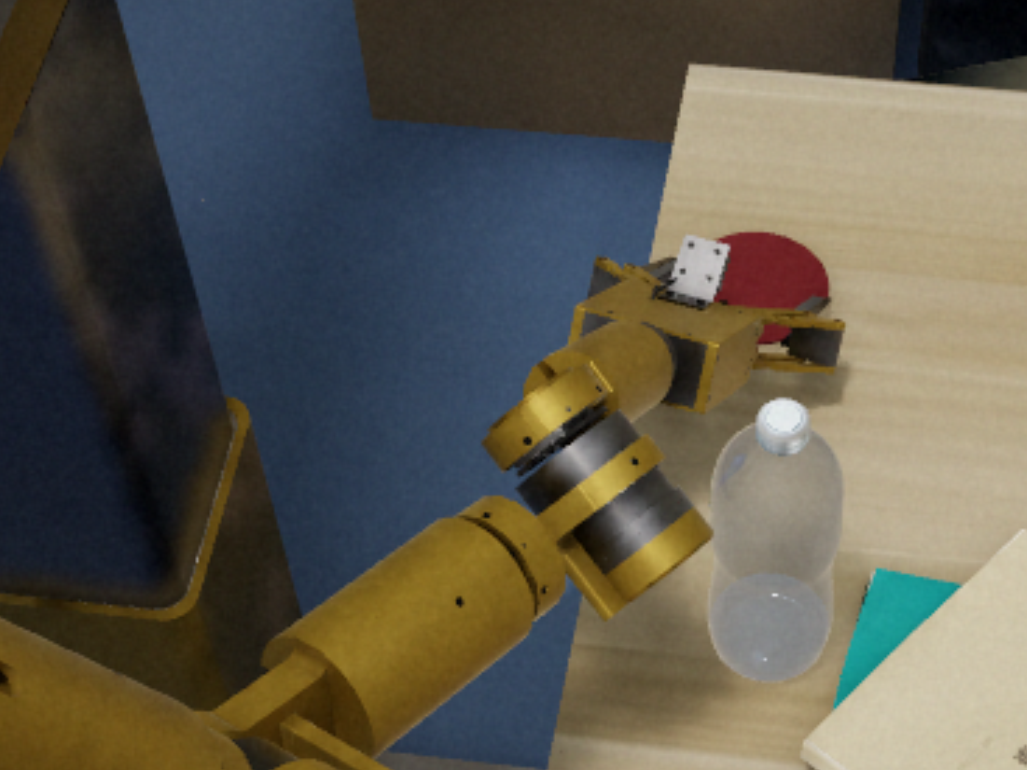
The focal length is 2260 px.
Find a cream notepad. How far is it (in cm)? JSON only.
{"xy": [1006, 693], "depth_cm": 121.3}
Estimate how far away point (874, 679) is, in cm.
122.2
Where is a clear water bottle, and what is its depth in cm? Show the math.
Position in the image: (754, 581)
Edge pixels: (713, 549), (833, 559)
Apparent size = √((833 − 713)² + (559 − 549)²) = 120 px
Physical size ≈ 6.2 cm
Depth = focal length × physical size ÷ apparent size = 2260 × 6.2 ÷ 120 = 116.8 cm
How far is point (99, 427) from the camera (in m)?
1.151
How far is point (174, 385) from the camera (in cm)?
123.7
